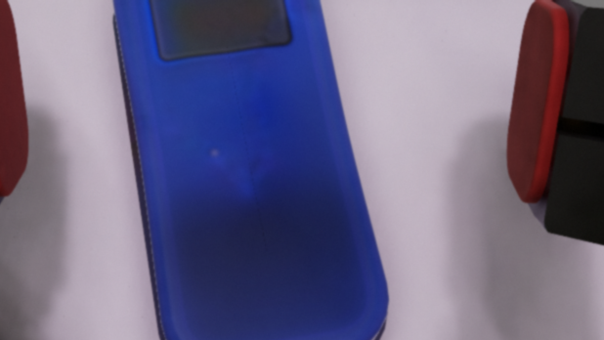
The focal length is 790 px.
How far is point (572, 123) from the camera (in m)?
0.139
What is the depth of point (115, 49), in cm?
22.2
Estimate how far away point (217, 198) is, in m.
0.187
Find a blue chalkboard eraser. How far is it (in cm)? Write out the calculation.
Position in the image: (287, 292)
Endpoints: (138, 202), (357, 169)
Size in pixels = √((357 − 138)² + (202 − 169)²) = 221 px
Physical size ≈ 5.5 cm
Depth = focal length × physical size / size in pixels = 790 × 5.5 / 221 = 19.7 cm
